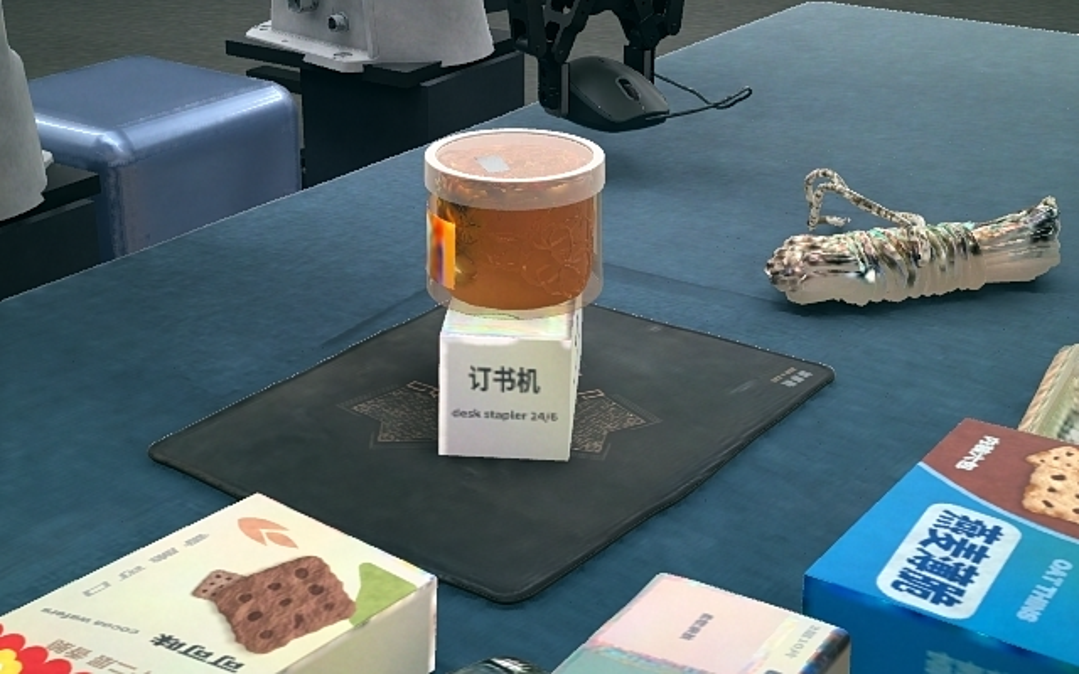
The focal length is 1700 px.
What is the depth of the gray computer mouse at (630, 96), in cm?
116.3
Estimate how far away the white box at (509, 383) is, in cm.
78.2
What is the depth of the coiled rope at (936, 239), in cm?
98.3
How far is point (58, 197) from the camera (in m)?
1.116
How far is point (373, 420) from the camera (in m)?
0.813
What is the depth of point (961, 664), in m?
0.559
